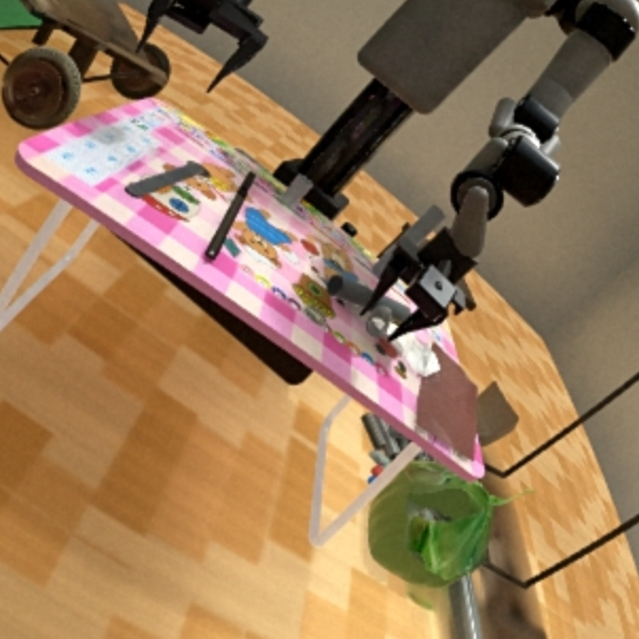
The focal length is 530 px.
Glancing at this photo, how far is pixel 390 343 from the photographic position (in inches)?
26.16

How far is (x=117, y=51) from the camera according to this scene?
1018mm

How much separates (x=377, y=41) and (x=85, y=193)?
635 millimetres

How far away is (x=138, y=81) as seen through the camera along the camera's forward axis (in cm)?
157.0

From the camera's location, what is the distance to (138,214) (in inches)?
19.06

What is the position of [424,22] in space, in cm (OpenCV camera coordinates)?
(18.1, -52.3, 82.8)

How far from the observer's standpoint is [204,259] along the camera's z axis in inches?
19.84

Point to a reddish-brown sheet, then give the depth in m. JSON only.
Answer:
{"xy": [453, 407], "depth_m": 0.658}

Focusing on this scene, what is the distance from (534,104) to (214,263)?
0.547 m

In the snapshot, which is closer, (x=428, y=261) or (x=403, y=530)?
(x=428, y=261)

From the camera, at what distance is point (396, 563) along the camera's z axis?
2.607 ft

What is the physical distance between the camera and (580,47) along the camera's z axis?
27.45 inches

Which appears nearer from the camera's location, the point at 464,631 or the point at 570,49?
the point at 570,49

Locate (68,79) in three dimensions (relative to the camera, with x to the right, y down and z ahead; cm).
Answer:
(-51.5, -53.6, 98.6)

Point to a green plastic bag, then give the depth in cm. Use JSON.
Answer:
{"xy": [464, 498], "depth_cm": 87.5}

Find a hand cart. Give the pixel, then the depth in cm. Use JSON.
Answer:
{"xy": [41, 106], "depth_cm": 103.6}

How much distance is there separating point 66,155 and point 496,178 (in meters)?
0.435

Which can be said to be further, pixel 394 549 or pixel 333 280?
pixel 394 549

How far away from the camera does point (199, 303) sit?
0.925 meters

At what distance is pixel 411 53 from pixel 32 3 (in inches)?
32.24
